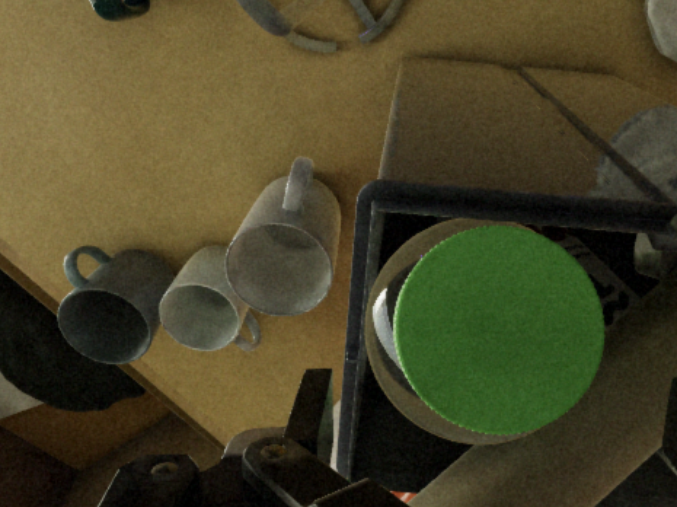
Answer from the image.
The estimated length of the tall white mug @ (280,281) is thirteen centimetres.
The real width of the green lidded container @ (481,348) is roughly six centimetres.
The direct distance between the tall white mug @ (280,281) and the gray blue mug @ (140,278) works out to fourteen centimetres.
